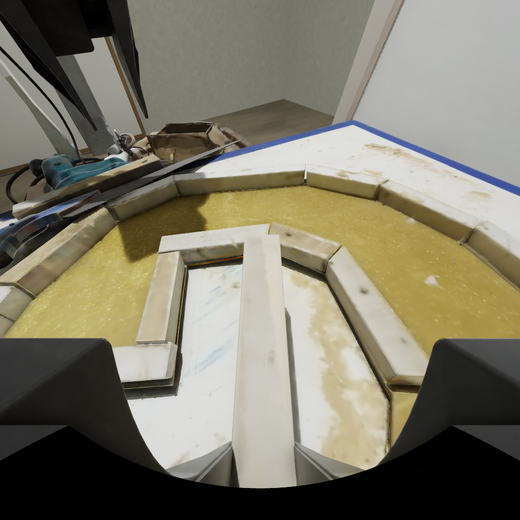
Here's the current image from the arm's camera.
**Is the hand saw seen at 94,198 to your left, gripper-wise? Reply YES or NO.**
YES

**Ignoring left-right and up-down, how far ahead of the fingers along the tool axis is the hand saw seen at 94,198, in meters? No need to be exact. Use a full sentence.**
In the gripper's forward direction, the gap from the tips to the hand saw seen at 94,198 measures 0.27 metres.

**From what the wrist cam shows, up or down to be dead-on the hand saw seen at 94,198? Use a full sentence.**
To face the hand saw seen at 94,198 head-on, the arm should shift in its camera frame up.

